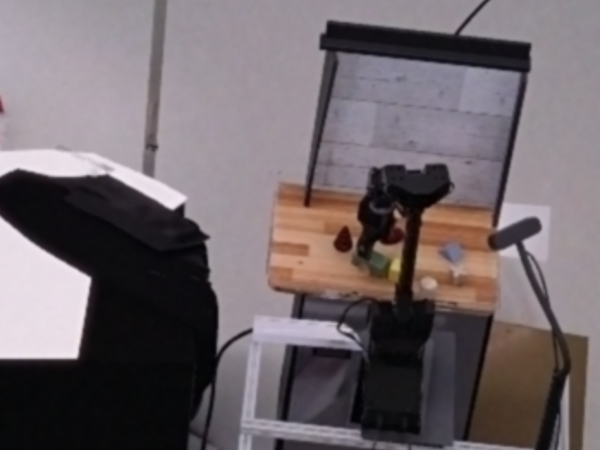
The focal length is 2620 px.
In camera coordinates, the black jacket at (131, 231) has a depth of 15 ft.
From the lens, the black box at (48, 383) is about 15 ft away.
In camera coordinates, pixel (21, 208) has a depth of 15 ft.
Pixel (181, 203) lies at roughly 15 ft from the camera.
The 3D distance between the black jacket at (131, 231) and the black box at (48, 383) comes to 1 ft.
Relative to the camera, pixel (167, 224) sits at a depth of 15 ft.
